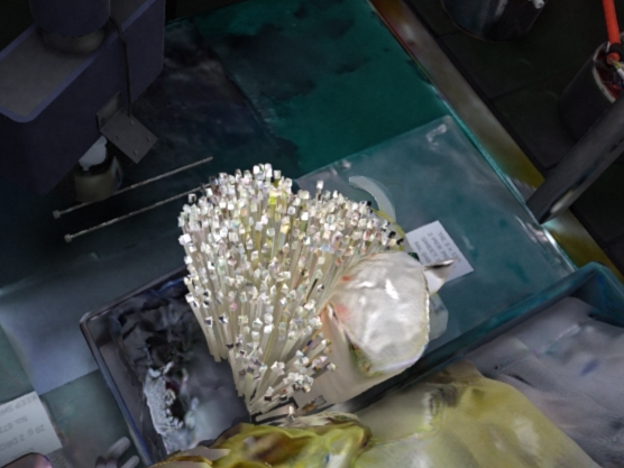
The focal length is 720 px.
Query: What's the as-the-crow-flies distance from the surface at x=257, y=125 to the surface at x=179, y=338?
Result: 269 millimetres
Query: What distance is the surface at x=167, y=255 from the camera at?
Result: 629 millimetres
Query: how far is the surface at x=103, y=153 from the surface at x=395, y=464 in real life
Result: 325 millimetres
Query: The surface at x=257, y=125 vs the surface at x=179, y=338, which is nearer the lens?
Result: The surface at x=179, y=338
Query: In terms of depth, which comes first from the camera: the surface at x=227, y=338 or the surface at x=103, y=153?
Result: The surface at x=227, y=338
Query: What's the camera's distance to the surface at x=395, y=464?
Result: 425 millimetres
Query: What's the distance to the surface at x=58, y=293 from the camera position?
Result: 592 millimetres
